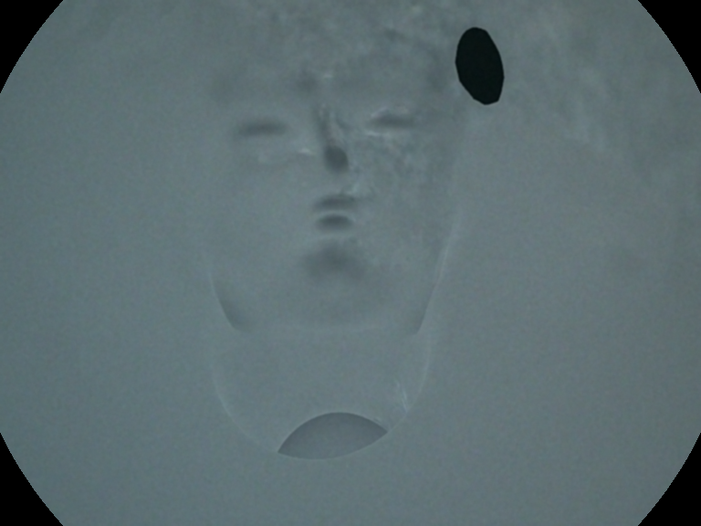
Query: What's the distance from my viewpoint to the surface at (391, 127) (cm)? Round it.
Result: Around 11 cm
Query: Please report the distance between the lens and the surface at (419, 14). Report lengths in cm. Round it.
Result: Around 7 cm
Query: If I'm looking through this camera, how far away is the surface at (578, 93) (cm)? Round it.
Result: Around 4 cm
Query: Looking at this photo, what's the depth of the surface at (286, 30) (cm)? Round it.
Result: Around 9 cm
